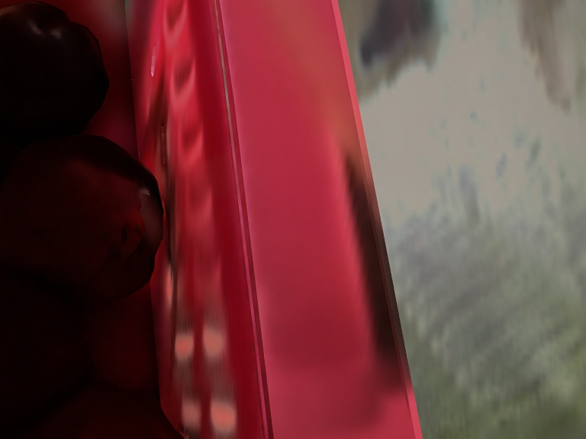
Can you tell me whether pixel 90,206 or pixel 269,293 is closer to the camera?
Pixel 269,293.

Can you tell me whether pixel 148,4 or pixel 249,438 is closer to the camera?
Pixel 249,438.

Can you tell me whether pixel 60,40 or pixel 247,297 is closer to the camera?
Pixel 247,297.

